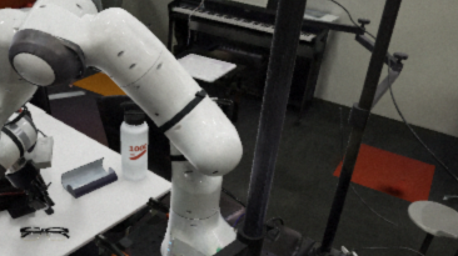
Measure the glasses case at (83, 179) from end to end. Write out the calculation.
Physical size ~ 17.7 cm
Endpoints: (64, 188), (111, 167)
Size in the image = sqrt((111 - 64)**2 + (188 - 167)**2) = 51 px
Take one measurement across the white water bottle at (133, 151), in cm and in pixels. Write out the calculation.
Physical size ~ 8.7 cm
Endpoints: (121, 151), (147, 151)
Size in the image = 147 - 121 = 26 px
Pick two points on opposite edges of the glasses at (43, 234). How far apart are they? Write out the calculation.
Physical size ~ 12.1 cm
Endpoints: (21, 234), (66, 234)
Size in the image = 66 - 21 = 45 px
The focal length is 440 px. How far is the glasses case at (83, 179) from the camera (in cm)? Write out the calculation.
Distance = focal length * physical size / size in the image = 440 * 17.7 / 51 = 152.7 cm
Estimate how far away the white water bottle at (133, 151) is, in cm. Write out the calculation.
Distance = focal length * physical size / size in the image = 440 * 8.7 / 26 = 147.2 cm
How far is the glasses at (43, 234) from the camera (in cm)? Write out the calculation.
Distance = focal length * physical size / size in the image = 440 * 12.1 / 45 = 118.3 cm
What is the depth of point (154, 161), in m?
2.038
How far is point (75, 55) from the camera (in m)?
0.702
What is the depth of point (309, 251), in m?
1.170
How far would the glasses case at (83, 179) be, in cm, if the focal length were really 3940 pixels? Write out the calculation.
Distance = focal length * physical size / size in the image = 3940 * 17.7 / 51 = 1367.4 cm
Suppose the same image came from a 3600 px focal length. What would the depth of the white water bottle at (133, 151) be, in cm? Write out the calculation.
Distance = focal length * physical size / size in the image = 3600 * 8.7 / 26 = 1204.6 cm
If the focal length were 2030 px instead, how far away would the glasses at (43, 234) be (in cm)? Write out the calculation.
Distance = focal length * physical size / size in the image = 2030 * 12.1 / 45 = 545.8 cm
